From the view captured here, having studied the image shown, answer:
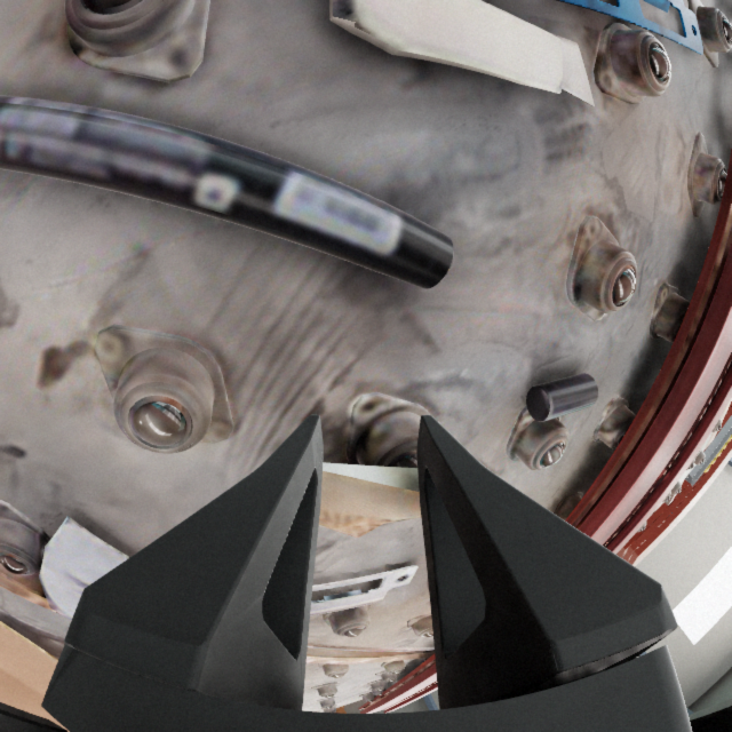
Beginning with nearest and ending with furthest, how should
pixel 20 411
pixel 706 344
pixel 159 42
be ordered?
pixel 159 42 → pixel 20 411 → pixel 706 344

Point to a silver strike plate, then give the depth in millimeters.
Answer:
(355,595), 178 millimeters

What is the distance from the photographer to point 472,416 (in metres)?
0.13

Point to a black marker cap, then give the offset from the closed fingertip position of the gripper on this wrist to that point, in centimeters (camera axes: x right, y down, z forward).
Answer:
(558, 398), offset (7.2, -0.6, 2.3)

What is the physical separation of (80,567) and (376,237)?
5.97 inches

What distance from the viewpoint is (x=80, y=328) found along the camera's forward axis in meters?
0.07

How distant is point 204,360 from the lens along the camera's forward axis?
3.33 inches

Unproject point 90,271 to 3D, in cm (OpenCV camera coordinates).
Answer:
(-6.3, -2.2, 6.5)

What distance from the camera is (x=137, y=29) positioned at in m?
0.04

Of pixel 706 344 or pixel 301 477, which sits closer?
pixel 301 477

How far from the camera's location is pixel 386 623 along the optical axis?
0.797 feet

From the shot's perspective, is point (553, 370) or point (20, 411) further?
point (553, 370)

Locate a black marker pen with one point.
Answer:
(120, 149)

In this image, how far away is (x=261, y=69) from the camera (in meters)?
0.06

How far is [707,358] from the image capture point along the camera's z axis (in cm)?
11.9

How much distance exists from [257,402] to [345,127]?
7.4 cm

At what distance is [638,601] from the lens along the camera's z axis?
0.03 metres

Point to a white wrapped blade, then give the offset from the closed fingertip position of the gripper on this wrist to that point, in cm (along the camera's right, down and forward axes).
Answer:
(530, 46), offset (4.2, -10.3, -3.9)

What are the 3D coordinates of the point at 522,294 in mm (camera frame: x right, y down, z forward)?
(51, -23, 110)

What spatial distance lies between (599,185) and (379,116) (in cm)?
8.3

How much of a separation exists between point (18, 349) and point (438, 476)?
11.0 centimetres
